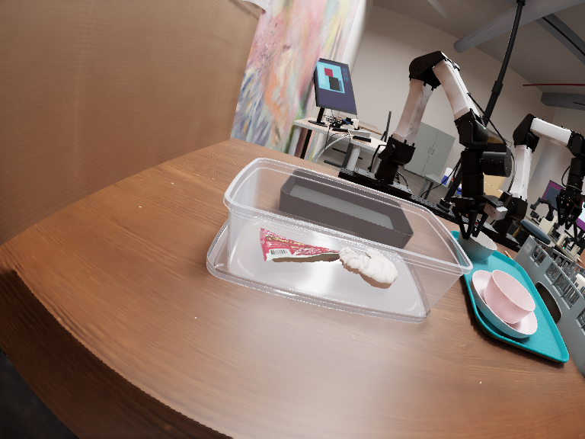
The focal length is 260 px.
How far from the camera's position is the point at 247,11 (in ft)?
1.907

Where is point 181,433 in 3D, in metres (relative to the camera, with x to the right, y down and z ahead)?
(-0.085, 0.164, 0.138)

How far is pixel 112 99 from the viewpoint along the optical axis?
0.332m

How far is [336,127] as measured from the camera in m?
1.764

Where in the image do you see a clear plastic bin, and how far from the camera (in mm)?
(267,198), 429 mm

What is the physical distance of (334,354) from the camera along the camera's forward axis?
0.246 meters

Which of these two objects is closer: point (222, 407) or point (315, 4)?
point (222, 407)

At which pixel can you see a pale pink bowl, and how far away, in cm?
[505,296], 32.2 cm

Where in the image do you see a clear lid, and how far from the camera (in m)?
(217, 262), 0.317 m

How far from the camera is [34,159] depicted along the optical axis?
226 mm

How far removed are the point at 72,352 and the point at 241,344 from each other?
169 mm

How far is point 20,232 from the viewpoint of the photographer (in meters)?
0.228

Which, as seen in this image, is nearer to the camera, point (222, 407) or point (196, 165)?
point (222, 407)

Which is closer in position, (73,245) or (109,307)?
(109,307)

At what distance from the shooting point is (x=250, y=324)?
0.839ft

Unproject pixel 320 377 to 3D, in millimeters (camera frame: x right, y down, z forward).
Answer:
(27, 153, 218)

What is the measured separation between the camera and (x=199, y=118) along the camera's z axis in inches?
24.80

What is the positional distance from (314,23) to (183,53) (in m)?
1.209

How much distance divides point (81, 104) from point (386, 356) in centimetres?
54.5

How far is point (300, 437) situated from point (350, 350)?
0.381 feet
